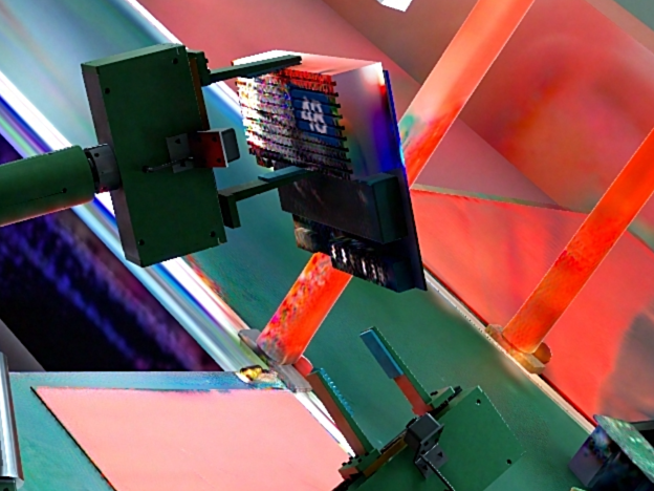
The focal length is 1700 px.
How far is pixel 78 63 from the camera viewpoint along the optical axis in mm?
2629

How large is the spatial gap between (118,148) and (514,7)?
79.1 centimetres

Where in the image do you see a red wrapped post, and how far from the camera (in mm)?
[439,107], 1961 mm

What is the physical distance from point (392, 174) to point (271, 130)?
0.435 feet

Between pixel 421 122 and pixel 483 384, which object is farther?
pixel 483 384

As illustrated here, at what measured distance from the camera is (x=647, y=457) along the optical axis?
7.572 ft

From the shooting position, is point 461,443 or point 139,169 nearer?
point 139,169

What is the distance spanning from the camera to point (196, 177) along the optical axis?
128.1 cm

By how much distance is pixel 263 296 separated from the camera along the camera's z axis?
2262 millimetres

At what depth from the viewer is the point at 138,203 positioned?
4.150 feet

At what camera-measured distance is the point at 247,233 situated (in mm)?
2428

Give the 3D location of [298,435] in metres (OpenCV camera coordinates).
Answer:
(-0.033, 0.218, 1.956)

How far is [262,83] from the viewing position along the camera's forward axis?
1364 millimetres

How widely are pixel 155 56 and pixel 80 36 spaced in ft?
5.028

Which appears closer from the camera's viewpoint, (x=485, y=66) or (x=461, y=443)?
(x=461, y=443)

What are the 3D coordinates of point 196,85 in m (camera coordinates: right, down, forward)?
(-0.097, -0.119, 1.274)

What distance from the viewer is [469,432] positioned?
55.77 inches

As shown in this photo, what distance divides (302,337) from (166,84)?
2.775 feet
